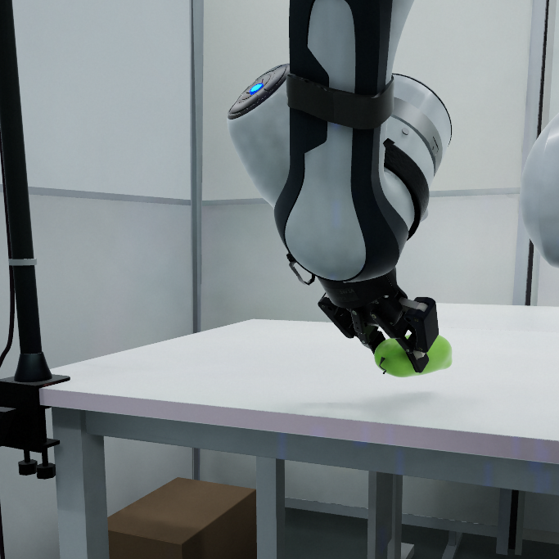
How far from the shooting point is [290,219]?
0.542m

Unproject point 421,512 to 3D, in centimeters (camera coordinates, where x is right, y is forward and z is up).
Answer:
(43.1, 215.7, -71.2)

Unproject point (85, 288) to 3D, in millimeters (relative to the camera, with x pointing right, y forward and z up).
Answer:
(-506, 1880, -26)

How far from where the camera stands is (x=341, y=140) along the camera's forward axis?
0.483 m

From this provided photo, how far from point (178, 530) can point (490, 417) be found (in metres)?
1.214

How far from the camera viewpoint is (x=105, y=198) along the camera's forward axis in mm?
1949

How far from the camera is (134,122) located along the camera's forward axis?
2.068 metres

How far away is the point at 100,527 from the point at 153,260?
123.0cm

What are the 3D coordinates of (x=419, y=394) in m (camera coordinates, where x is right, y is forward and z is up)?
(0.169, 0.871, -0.140)

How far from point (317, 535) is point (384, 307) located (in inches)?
67.08

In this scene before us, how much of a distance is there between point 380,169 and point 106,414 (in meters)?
0.595

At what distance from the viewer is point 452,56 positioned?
2.062 m

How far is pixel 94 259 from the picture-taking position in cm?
191.2

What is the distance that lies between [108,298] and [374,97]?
5.263 feet

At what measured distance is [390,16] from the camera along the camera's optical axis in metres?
0.436

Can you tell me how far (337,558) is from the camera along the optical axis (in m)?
2.085

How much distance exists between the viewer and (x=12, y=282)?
0.952 metres

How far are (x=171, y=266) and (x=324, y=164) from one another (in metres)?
1.776
